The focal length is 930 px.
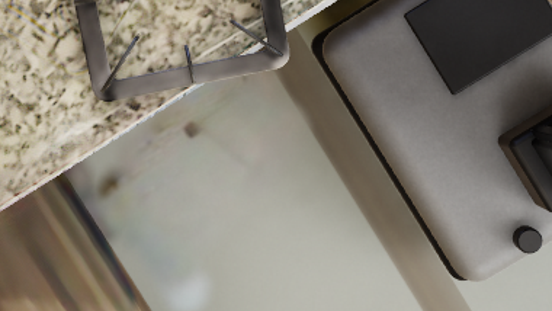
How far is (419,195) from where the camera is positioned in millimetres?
1504

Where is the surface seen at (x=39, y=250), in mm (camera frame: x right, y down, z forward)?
(-339, 137, 1335)

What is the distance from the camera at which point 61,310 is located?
1283mm

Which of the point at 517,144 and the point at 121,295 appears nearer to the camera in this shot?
the point at 517,144

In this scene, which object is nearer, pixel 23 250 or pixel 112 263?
pixel 23 250

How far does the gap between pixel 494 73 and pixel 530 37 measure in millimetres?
78

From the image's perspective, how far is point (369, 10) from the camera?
1.483m

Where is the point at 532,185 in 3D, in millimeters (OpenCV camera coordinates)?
(382, 44, 1417)

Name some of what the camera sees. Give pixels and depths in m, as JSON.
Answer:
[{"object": "dark grey burner grate", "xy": [275, 21], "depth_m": 0.829}]

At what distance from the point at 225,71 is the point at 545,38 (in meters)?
0.789

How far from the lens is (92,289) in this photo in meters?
1.455

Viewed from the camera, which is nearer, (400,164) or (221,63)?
(221,63)

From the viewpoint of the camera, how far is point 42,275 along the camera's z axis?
1.291m

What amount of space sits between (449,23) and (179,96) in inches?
26.39

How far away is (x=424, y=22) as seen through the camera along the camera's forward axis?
1.459m

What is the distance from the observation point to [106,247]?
1.672 meters

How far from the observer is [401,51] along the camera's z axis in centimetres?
147.0

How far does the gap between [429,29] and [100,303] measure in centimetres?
66.6
